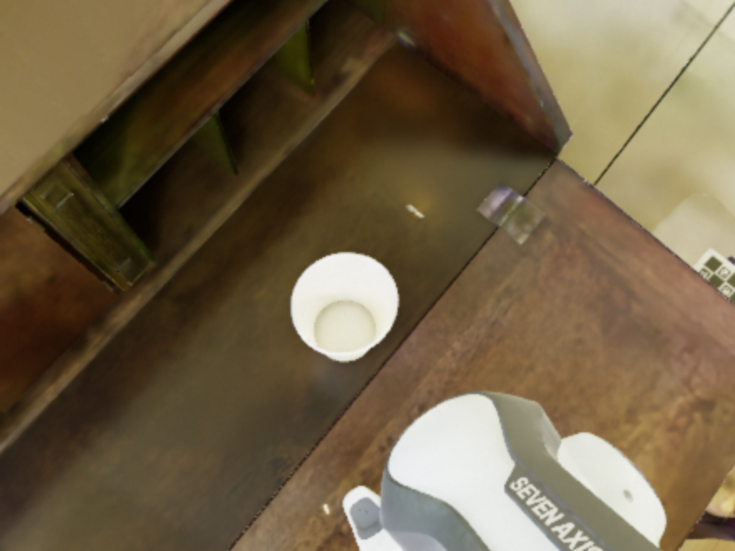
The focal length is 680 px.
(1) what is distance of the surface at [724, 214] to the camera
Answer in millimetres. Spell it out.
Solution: one thousand ninety-six millimetres
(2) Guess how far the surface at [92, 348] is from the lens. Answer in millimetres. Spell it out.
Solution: six hundred fifty-four millimetres
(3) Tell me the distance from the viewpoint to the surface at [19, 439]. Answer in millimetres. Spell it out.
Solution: six hundred thirty-one millimetres
